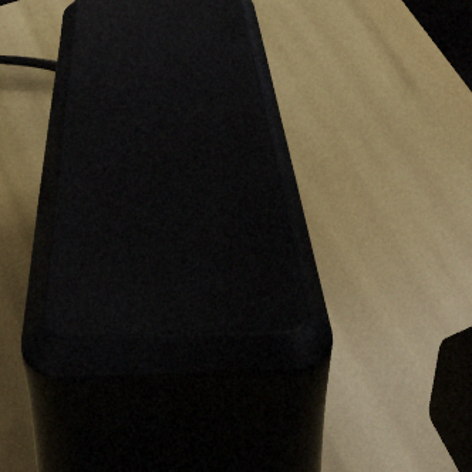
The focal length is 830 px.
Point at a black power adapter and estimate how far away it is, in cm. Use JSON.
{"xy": [132, 273], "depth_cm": 8.3}
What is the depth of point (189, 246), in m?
0.085
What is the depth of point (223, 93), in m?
0.106
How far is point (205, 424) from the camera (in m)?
0.081
